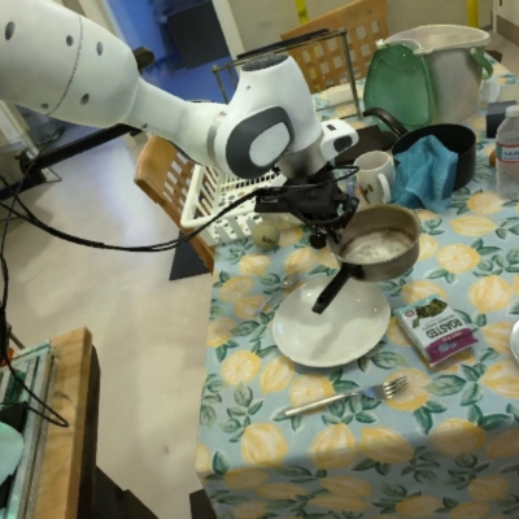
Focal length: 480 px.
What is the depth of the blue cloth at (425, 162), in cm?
105.1
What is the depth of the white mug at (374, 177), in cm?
108.3
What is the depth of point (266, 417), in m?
0.806
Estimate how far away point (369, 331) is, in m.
0.861
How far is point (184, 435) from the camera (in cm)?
173.0
